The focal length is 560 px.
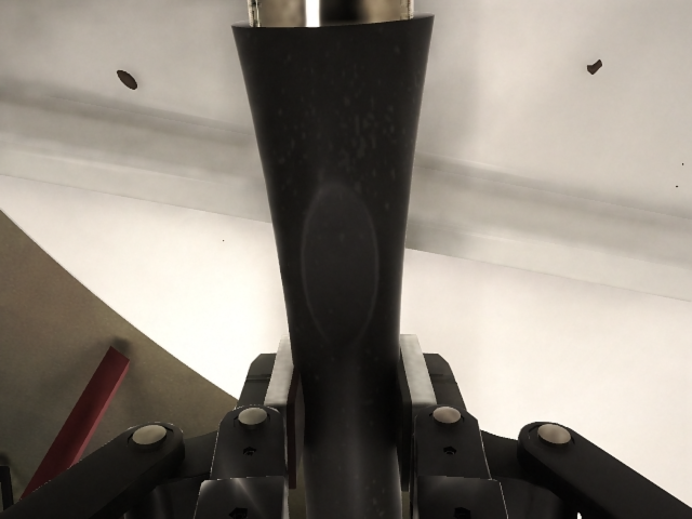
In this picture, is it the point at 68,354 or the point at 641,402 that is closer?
the point at 641,402

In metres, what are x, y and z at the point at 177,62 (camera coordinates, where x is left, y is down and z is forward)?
(0.050, -0.059, 0.168)

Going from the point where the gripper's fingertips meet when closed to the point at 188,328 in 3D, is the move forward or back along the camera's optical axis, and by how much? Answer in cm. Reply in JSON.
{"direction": "forward", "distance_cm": 6.7}

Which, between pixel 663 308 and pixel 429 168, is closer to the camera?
pixel 429 168

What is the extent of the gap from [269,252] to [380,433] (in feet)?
0.298

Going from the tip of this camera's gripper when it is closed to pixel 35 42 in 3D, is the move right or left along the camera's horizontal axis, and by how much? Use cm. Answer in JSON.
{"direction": "left", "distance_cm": 9.2}

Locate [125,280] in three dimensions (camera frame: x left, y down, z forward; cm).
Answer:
(8.2, 0.8, 21.0)

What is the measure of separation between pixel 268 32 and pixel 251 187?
5.1 cm

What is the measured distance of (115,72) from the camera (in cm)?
17.0

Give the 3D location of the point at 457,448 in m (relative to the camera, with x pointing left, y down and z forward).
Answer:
(-0.020, 0.033, 0.099)

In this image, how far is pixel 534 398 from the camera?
0.236 meters

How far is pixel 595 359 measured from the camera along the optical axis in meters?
0.225

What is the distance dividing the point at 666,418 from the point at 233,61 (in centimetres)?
22.5

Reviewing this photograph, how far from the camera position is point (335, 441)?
131mm

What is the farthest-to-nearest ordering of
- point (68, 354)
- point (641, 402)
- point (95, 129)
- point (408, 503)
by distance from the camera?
point (408, 503)
point (68, 354)
point (641, 402)
point (95, 129)

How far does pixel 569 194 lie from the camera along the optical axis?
18.5 cm

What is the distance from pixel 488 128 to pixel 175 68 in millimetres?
97

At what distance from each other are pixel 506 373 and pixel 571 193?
0.269 feet

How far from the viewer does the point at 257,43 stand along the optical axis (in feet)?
0.387

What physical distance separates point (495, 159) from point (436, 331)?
7.3cm

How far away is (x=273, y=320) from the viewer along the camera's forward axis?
21.8 cm

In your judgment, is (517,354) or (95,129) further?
(517,354)

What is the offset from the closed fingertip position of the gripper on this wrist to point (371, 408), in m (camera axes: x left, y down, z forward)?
(-0.005, 0.005, -0.025)

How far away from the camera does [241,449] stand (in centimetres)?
9.9

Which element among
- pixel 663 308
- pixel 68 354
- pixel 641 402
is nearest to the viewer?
pixel 663 308

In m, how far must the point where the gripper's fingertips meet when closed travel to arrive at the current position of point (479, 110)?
0.088

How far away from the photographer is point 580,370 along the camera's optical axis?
0.228 m
